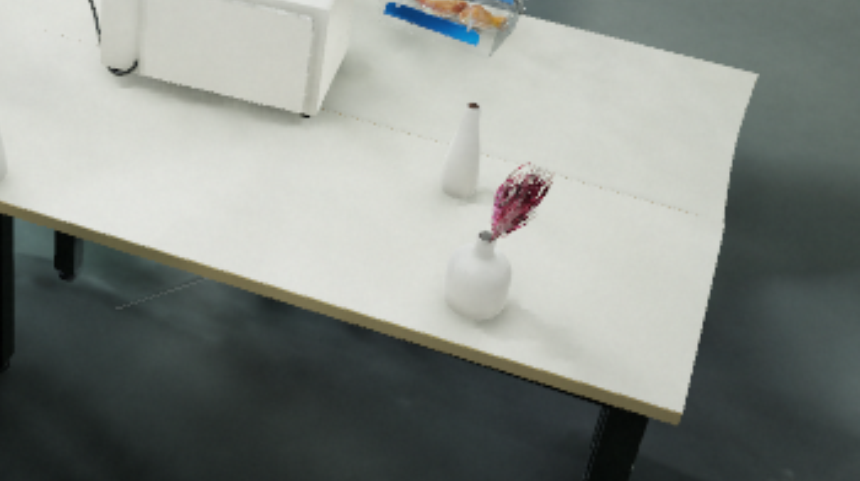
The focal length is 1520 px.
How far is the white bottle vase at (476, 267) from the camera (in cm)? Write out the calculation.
True size: about 10.2 cm
Endpoints: (476, 233), (476, 319)
Size in pixels = 319 - 233 = 86 px
Distance from the camera = focal length * true size / size in pixels = 1520 * 10.2 / 86 = 180.3 cm
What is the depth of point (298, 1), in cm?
195.9
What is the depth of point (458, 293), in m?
1.74
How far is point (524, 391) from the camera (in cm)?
276.7
